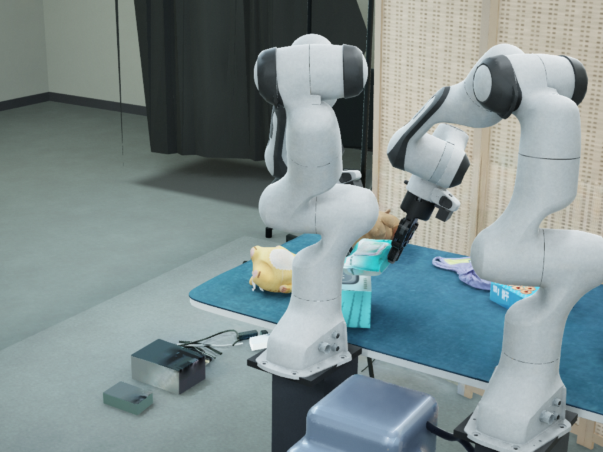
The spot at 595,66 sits 2.99 m from the camera.
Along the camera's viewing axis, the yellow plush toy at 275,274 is 2.48 m out.
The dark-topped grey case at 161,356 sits 3.66 m from the camera.
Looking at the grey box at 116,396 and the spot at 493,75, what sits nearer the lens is the spot at 493,75.
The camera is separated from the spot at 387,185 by 3.70 m.
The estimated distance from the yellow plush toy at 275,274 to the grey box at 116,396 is 1.25 m.
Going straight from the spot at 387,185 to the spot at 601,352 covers 1.60 m.
